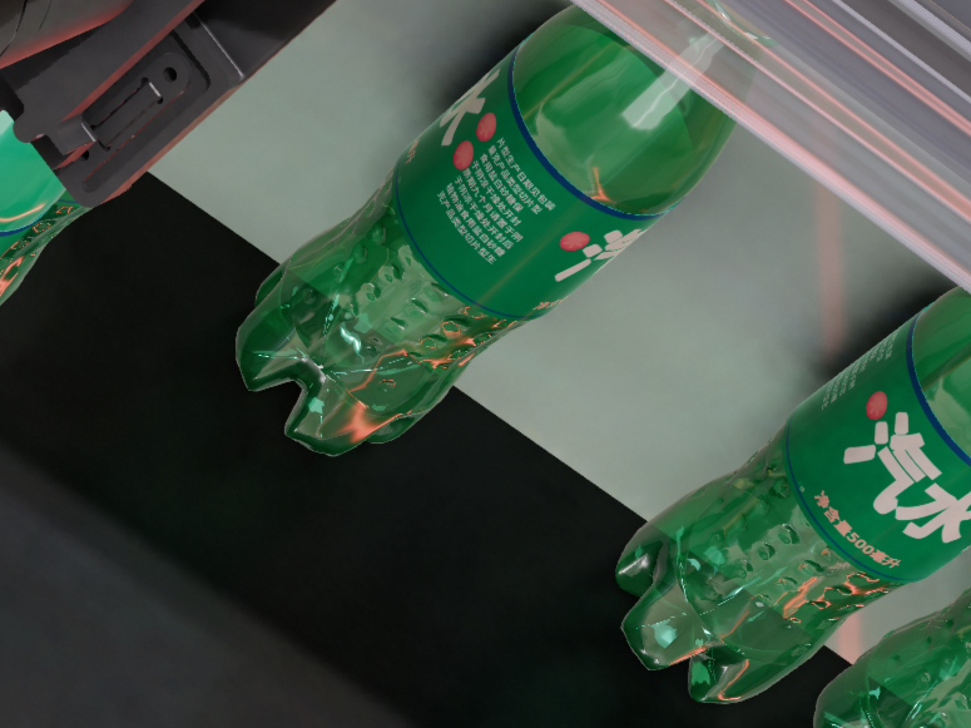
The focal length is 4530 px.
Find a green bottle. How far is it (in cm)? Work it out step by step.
Location: (490, 162)
Edge pixels: (399, 156), (543, 314)
Span in pixels = √((543 - 399)² + (314 - 156)²) = 214 px
Physical span ≈ 6.0 cm
Depth = focal length · physical span / span in pixels = 4530 · 6.0 / 214 = 127.0 cm
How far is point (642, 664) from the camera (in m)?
1.354
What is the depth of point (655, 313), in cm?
133.3
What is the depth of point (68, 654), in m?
1.231
